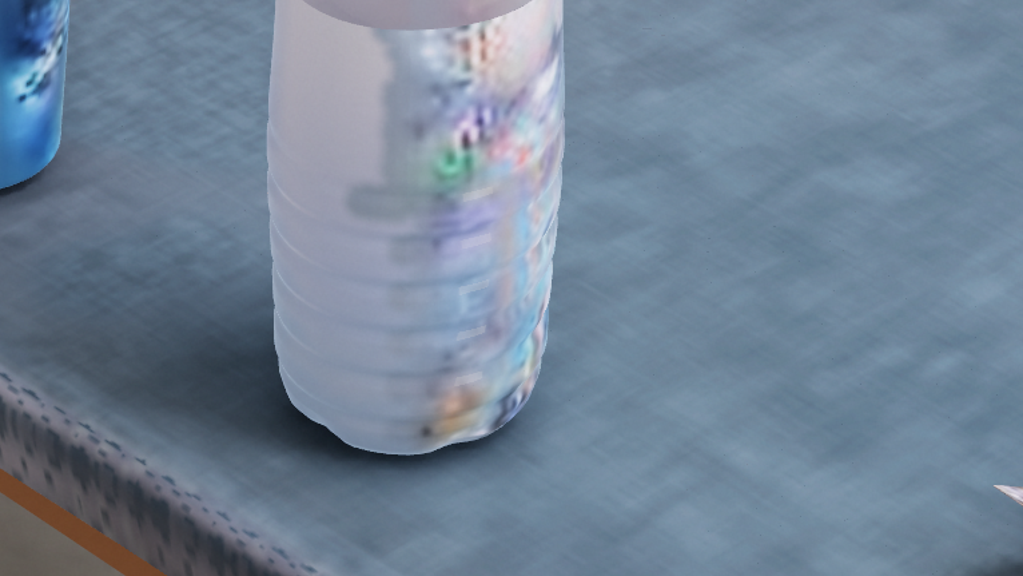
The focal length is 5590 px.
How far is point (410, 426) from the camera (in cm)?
110.5
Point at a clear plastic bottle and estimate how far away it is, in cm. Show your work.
Position in the image: (389, 357)
Edges: (267, 138), (564, 138)
Span in the image = 564 - 267 = 297 px
Physical span: about 5.8 cm
Distance from the camera = focal length * physical span / span in the image = 5590 * 5.8 / 297 = 109.2 cm
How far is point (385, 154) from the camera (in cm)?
107.1
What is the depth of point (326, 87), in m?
1.070
